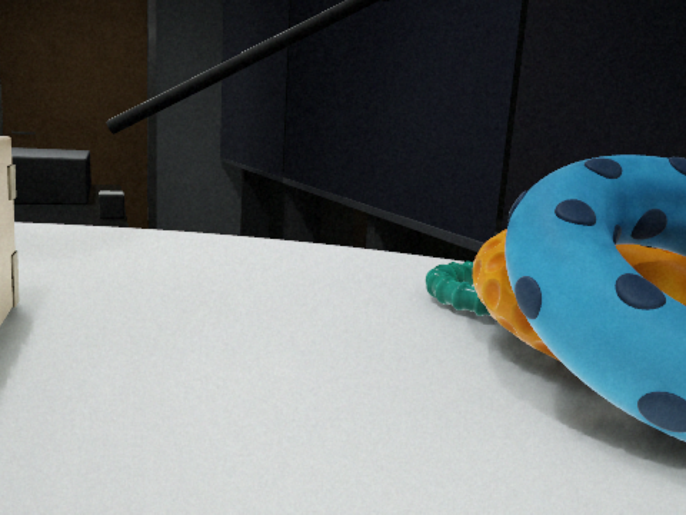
the depth at the spot at pixel [186, 85]? Measure in centimetres. Digits only.
Answer: 93.9
Out of the spot at pixel [266, 376] and the spot at pixel [648, 402], which one is the farther away?
Answer: spot at pixel [266, 376]
Which is closer: the spot at pixel [629, 318], the spot at pixel [493, 281]?
Answer: spot at pixel [629, 318]
In three-dimensional space, how far apart are the spot at pixel [468, 344] and the spot at pixel [266, 376]? Measure in centimetres. Digits only.
Answer: 7.2
Using depth, how far is the spot at pixel [186, 85] from the spot at pixel [493, 281]? Measure in centimetres. Digits only.
Answer: 85.9
